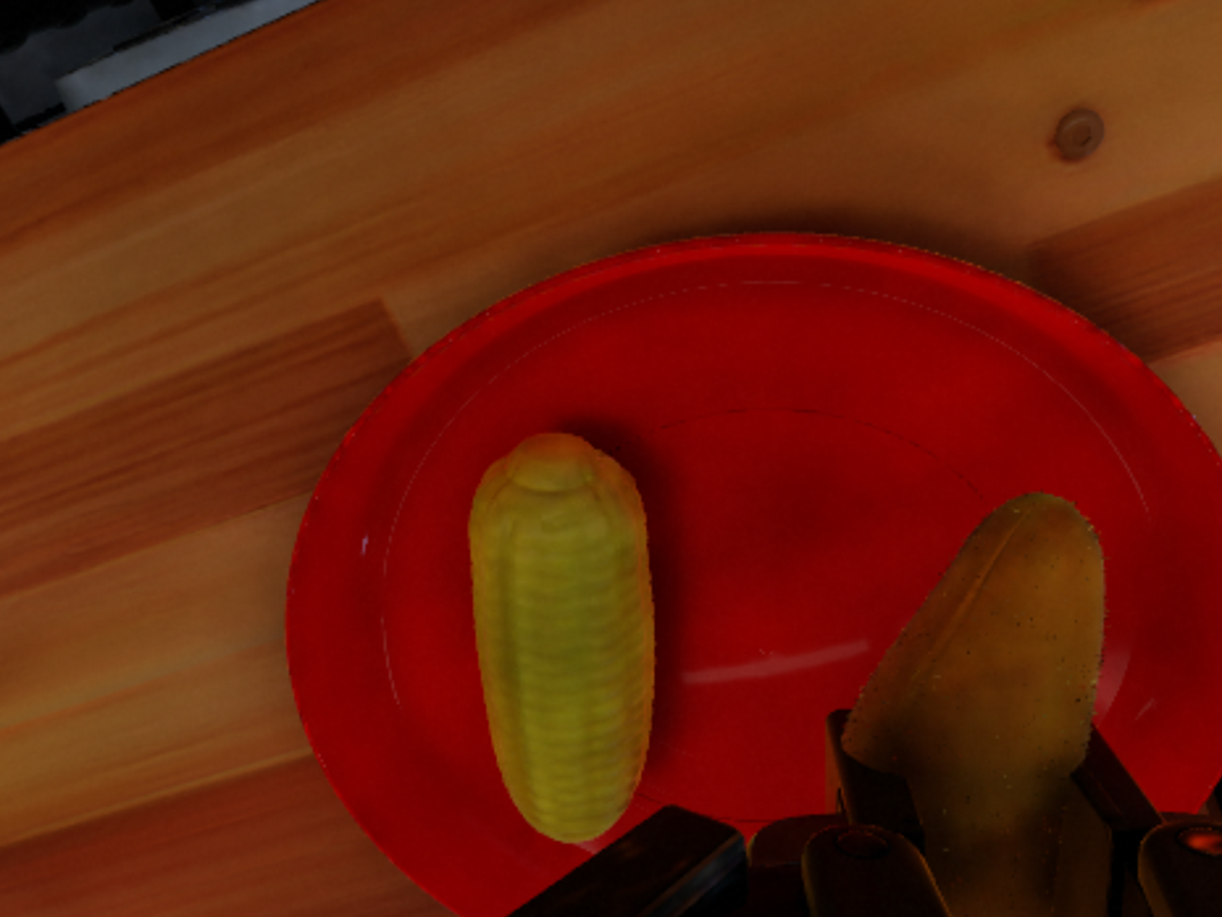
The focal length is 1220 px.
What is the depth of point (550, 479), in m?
0.203
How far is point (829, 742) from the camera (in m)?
0.157
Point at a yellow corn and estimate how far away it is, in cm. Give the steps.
Position in the image: (589, 610)
Opposite edges: (476, 643), (653, 632)
Span in the image = √((653 - 476)² + (643 - 632)²) = 177 px
True span ≈ 3.2 cm
Distance from the camera = focal length × true span / span in the image = 1220 × 3.2 / 177 = 22.1 cm
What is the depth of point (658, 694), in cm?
25.6
